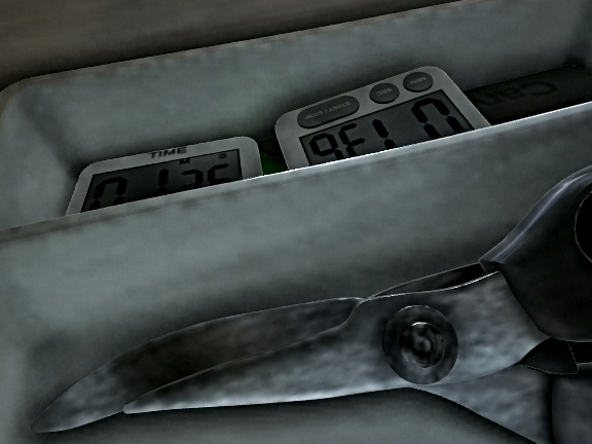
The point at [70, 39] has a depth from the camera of 0.166 m.
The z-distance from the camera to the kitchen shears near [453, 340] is 0.099 m.
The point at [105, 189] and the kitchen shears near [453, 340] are 0.137 m apart.
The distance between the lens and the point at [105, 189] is 0.160 m.
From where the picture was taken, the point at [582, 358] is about 0.118 m away.
